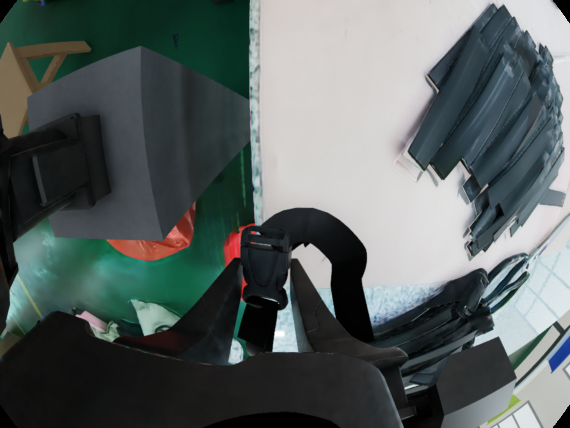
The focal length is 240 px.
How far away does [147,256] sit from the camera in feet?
2.878

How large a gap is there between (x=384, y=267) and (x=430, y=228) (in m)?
0.049

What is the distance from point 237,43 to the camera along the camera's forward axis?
68.5 cm

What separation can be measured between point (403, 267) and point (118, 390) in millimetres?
203

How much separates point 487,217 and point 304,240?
17.6 cm

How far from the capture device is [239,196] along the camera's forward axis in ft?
3.035

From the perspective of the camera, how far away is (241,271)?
12.5 cm

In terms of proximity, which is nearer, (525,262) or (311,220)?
(311,220)

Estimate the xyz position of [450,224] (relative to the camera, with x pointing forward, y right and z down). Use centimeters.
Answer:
(16.3, 13.7, 0.9)

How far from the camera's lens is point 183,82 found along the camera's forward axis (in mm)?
186

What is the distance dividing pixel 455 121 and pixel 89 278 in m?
1.727

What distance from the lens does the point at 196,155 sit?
23.8 centimetres

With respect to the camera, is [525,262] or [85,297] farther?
[85,297]

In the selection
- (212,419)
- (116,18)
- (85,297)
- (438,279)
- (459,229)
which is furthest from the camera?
(85,297)

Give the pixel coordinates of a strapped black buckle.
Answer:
(264,261)

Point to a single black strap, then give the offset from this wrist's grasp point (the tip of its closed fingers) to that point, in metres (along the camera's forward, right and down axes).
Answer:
(548, 200), offset (0.029, 0.337, -0.044)

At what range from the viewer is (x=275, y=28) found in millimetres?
106

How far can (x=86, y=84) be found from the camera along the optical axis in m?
0.109

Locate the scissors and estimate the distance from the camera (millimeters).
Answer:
(551, 237), 177 millimeters

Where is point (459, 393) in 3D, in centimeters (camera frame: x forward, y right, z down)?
(4.0, 4.9, 5.0)
